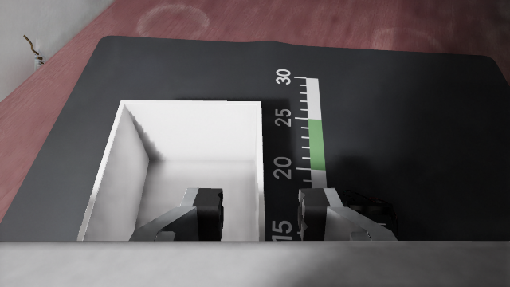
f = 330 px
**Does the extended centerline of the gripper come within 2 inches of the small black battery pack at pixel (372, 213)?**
No

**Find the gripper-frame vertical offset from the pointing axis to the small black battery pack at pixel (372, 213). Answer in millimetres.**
Down 44 millimetres

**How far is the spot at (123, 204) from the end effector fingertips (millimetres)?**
Approximately 98 millimetres

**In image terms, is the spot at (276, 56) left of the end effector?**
No

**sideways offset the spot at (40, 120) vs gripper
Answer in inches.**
Left 7.1 inches

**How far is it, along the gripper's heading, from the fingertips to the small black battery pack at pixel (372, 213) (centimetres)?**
Approximately 5.8 centimetres

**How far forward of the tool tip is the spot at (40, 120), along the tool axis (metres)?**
Approximately 0.137 metres

